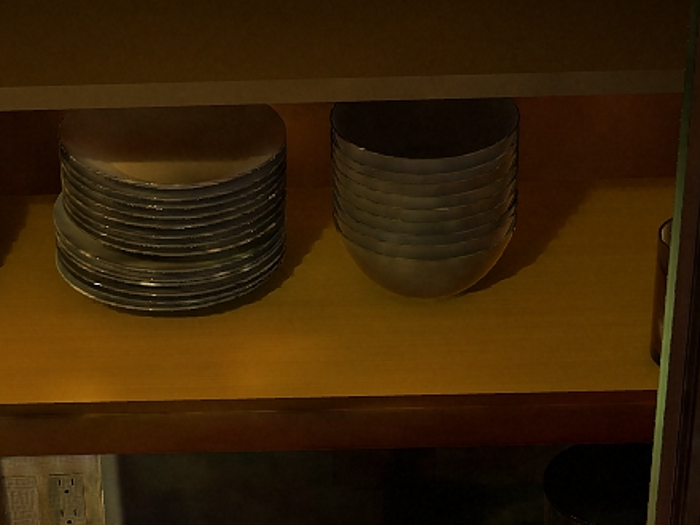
**Question:** Camera-to-soup bowl at <412, 271> range in meters? Format: JSON
**Answer:** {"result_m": 1.76}

**Question:** Depth comparison between the spot at <236, 444> and the spot at <629, 115>: which is farther? Format: JSON
**Answer:** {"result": "spot at <629, 115>"}

**Question:** Give me the depth of the spot at <525, 498>. In meters, please. Format: JSON
**Answer:** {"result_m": 2.18}

**Question:** Could you work out the distance between the spot at <611, 501> and the soup bowl at <412, 271> in meters? Format: JSON
**Answer:** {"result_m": 0.35}

**Question:** Is the gap between the camera and the spot at <361, 241> smaller than 4 m? Format: JSON
**Answer:** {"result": true}

**Question:** Could you work out the distance between the spot at <361, 241> and the spot at <365, 70> in meters? Format: JSON
**Answer:** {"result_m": 0.22}

**Question:** Estimate how far from the lens the spot at <365, 70> is. In meters, please. Format: JSON
**Answer:** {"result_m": 1.58}

**Question:** What is the Euclidean distance between the spot at <236, 444> and the spot at <525, 498> in meters? Format: JSON
**Answer:** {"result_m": 0.58}

